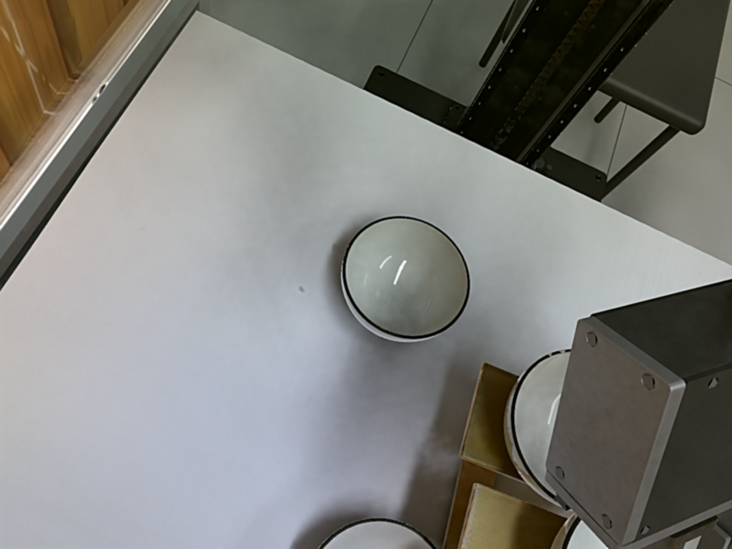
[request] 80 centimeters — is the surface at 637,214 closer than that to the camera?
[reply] No.
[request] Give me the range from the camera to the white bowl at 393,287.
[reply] 62.5 centimeters.
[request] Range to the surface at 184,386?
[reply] 56.0 centimeters.
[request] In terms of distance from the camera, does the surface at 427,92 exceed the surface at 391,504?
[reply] Yes.
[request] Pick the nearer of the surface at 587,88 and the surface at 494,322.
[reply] The surface at 494,322.
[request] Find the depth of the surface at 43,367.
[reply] 54.1 centimeters.
